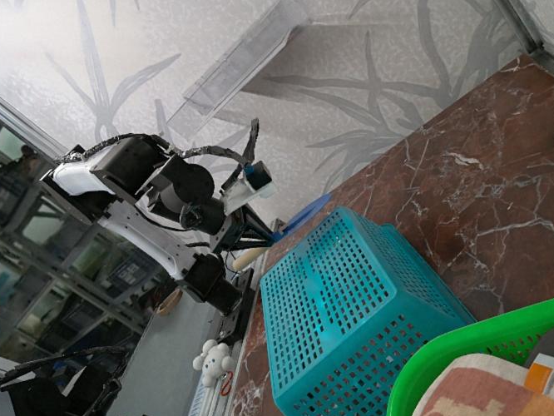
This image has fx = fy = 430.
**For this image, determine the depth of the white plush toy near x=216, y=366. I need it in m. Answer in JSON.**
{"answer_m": 0.814}

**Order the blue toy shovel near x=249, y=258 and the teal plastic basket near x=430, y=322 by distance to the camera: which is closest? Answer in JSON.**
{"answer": "teal plastic basket"}

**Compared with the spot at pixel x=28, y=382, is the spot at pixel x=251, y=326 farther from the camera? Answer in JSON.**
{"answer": true}

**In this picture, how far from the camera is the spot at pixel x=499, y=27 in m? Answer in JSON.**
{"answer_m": 0.850}

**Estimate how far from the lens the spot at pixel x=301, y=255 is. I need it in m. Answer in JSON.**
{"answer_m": 0.681}

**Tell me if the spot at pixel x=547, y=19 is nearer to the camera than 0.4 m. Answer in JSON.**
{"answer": false}

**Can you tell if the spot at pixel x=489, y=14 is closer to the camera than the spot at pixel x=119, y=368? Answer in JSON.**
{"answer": false}

